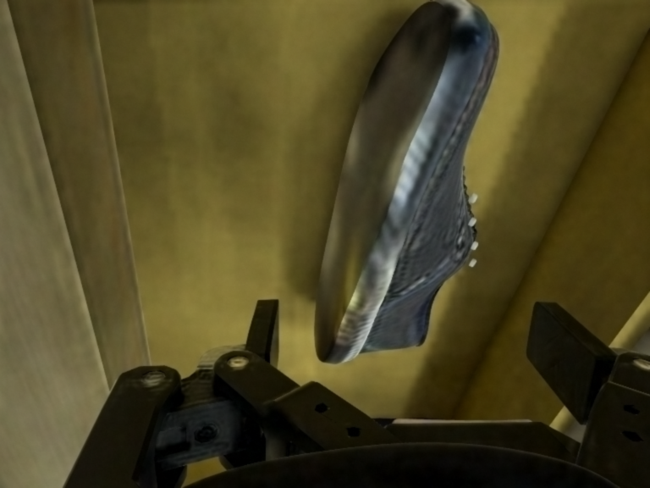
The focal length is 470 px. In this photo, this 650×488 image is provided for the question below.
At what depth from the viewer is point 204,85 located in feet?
0.876

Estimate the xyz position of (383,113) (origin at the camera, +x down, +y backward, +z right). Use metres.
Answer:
(-0.067, -0.240, 0.030)

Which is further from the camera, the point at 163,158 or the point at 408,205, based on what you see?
the point at 163,158

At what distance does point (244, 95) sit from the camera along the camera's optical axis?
0.886ft

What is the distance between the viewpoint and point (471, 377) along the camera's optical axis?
16.62 inches

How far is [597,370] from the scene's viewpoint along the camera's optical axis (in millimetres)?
124

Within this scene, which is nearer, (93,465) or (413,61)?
(93,465)

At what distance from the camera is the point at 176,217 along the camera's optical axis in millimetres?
323

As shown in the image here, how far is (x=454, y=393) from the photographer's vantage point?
1.435 feet

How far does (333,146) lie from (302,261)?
0.309ft

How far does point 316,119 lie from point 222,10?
0.076m

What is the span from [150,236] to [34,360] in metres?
0.179

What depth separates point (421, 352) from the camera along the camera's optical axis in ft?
1.324

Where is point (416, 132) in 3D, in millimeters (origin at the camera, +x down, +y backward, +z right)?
(-45, -189, 37)

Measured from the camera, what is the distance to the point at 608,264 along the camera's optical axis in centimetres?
25.4

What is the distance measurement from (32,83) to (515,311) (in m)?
0.336

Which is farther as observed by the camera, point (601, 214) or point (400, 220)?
point (601, 214)
